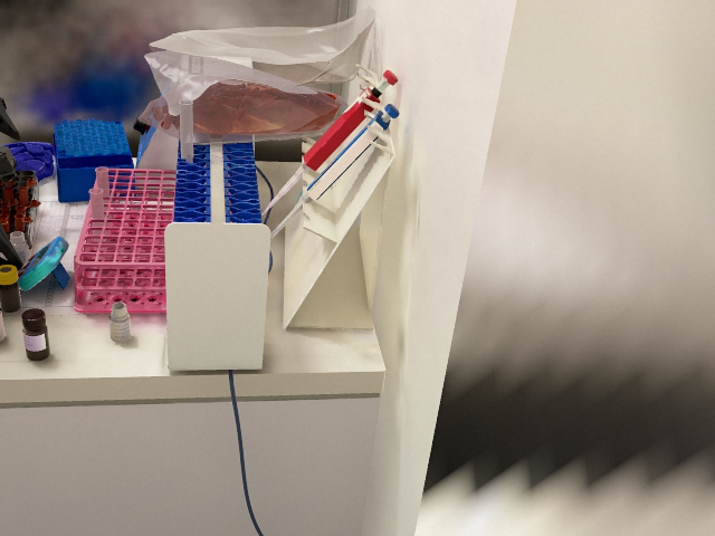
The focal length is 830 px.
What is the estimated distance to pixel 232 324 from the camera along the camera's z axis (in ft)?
2.811

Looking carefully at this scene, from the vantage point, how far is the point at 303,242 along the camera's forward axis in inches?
40.88

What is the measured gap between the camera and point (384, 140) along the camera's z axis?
2.873 ft

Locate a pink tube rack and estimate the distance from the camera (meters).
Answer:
(88, 262), 0.920 meters

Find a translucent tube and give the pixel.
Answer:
[97, 191]

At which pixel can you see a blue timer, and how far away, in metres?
(48,256), 0.954 metres

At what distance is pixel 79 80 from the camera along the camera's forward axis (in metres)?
1.295

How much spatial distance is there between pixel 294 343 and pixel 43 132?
2.143ft

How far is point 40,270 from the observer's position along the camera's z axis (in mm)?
950

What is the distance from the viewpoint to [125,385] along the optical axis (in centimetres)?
87.2

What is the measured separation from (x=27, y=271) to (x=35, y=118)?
1.482 ft

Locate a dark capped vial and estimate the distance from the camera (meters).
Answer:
[35, 347], 0.863 meters

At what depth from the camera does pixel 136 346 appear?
91.1 cm

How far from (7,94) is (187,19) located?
30.4cm

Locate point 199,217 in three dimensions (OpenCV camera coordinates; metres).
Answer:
(-0.172, -0.055, 0.906)

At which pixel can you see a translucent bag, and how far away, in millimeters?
(279, 65), 1024 millimeters

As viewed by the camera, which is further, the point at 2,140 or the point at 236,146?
the point at 2,140

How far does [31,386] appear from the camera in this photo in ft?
2.805

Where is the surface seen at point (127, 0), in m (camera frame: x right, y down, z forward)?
(-0.342, -0.398, 1.241)

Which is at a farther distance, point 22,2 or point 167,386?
point 22,2

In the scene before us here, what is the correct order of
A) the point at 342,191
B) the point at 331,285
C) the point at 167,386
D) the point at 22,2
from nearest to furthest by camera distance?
the point at 167,386 → the point at 342,191 → the point at 331,285 → the point at 22,2

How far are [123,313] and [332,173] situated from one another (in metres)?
0.272
